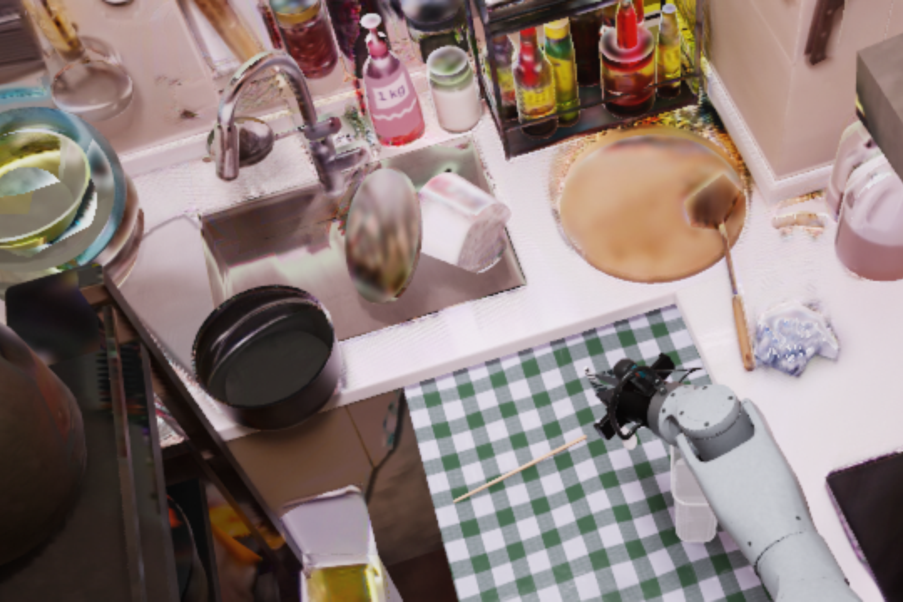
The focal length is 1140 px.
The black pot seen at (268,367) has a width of 0.8 feet.
